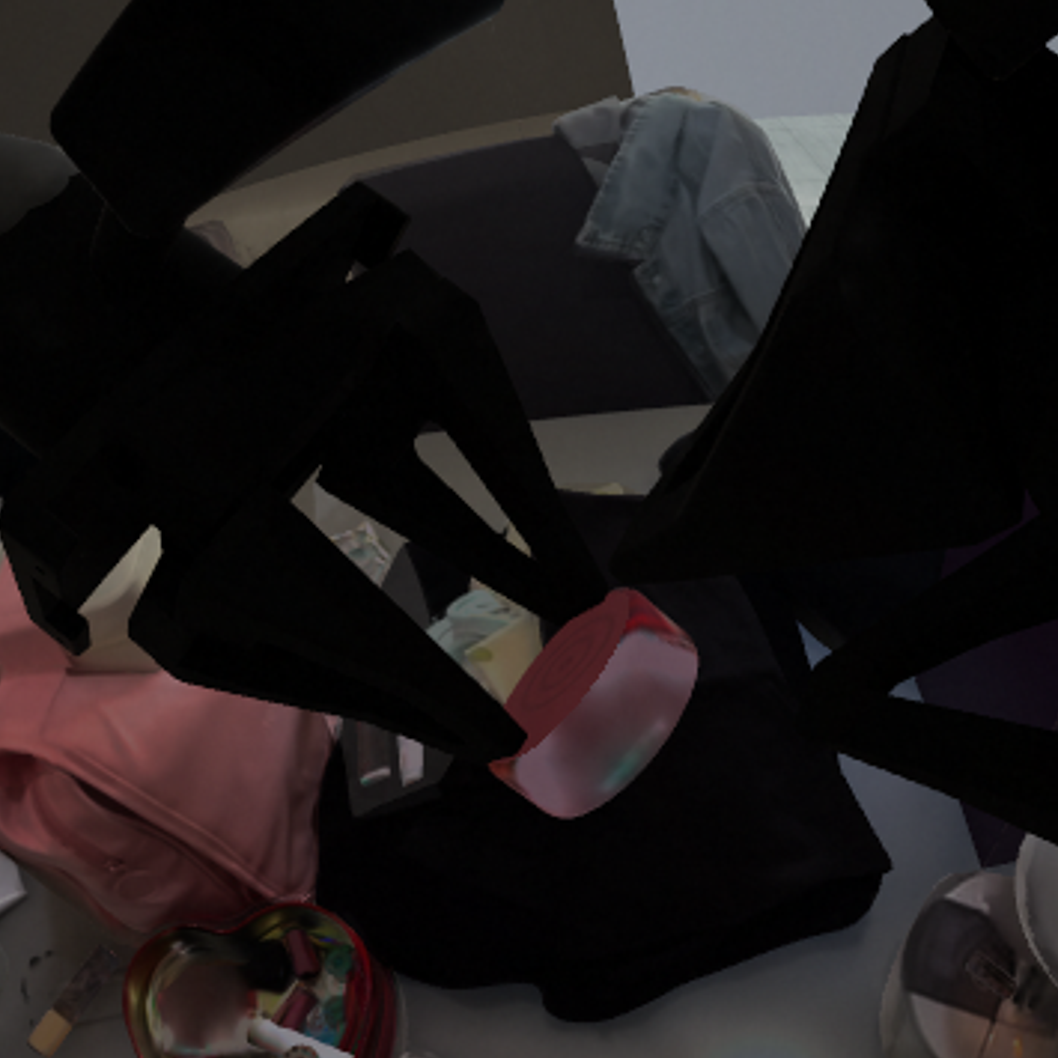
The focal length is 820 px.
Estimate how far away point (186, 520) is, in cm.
12.3
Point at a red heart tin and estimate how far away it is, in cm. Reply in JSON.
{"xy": [278, 922], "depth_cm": 36.4}
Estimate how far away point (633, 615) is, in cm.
14.8
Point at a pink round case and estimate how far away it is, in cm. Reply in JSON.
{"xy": [588, 704], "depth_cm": 14.0}
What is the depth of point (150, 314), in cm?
13.0
